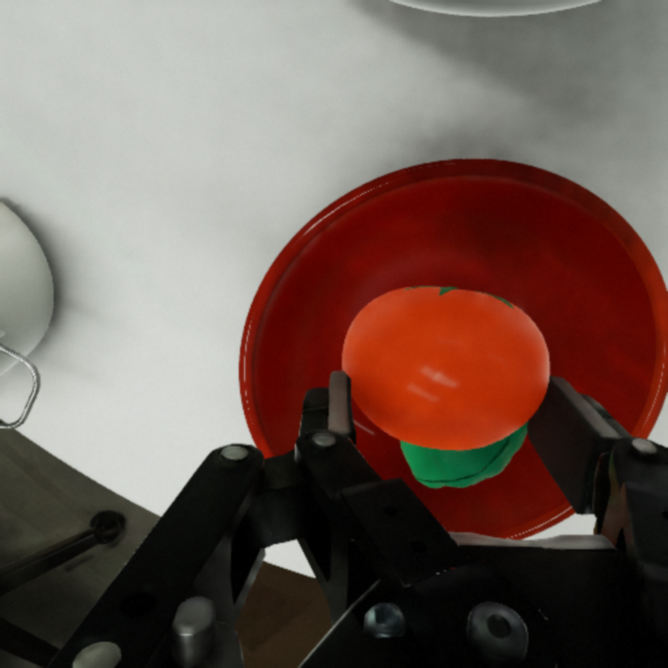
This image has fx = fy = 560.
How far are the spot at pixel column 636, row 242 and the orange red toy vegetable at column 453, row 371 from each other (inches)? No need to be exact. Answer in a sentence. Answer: Going straight from the spot at pixel column 636, row 242 to the orange red toy vegetable at column 453, row 371 covers 4 inches.
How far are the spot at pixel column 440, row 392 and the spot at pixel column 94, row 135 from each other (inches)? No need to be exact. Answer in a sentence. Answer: Going straight from the spot at pixel column 440, row 392 to the spot at pixel column 94, row 135 covers 7 inches.
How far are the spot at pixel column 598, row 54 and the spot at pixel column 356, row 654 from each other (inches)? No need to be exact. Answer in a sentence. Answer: Going straight from the spot at pixel column 598, row 54 to the spot at pixel column 356, row 654 covers 9 inches.
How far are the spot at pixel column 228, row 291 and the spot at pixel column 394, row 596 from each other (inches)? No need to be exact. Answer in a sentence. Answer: Going straight from the spot at pixel column 228, row 291 to the spot at pixel column 394, row 596 covers 7 inches.
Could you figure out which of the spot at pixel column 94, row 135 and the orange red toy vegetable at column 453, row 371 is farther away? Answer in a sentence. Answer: Out of the spot at pixel column 94, row 135 and the orange red toy vegetable at column 453, row 371, the one further from the camera is the spot at pixel column 94, row 135.
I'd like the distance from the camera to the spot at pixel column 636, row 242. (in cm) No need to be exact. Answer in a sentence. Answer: The distance between the lens and the spot at pixel column 636, row 242 is 19 centimeters.
